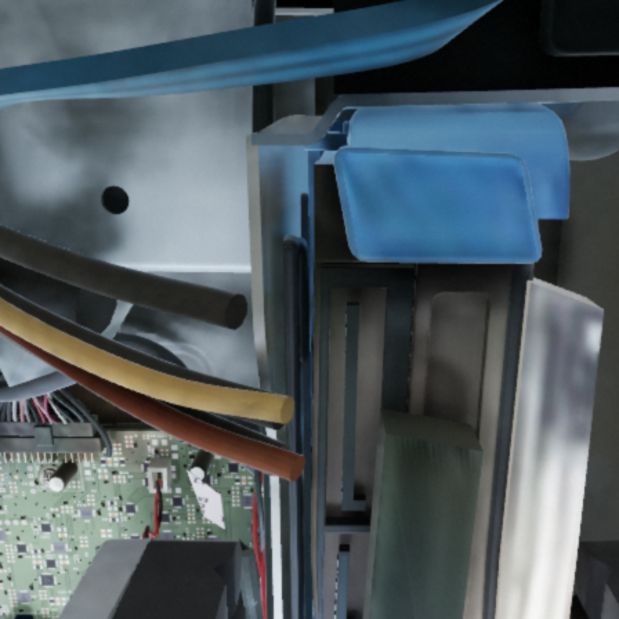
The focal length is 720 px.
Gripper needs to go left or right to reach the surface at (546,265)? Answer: Right, as far as I can tell.
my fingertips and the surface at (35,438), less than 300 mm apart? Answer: Yes.
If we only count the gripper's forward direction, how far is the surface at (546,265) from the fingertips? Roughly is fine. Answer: The surface at (546,265): 14 cm.
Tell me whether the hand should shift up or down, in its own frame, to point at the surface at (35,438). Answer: The gripper should go down.
